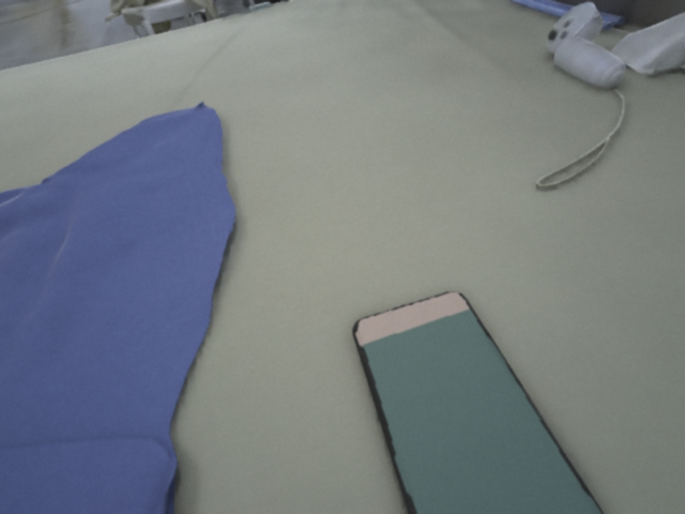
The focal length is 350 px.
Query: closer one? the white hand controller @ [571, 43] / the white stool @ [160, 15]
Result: white hand controller
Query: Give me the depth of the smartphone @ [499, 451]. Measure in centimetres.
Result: 15.4
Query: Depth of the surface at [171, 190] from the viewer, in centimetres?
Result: 33.0
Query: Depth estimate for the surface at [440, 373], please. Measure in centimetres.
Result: 18.2
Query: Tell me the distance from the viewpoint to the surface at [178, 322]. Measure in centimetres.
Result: 23.1
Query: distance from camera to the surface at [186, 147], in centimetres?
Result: 38.3
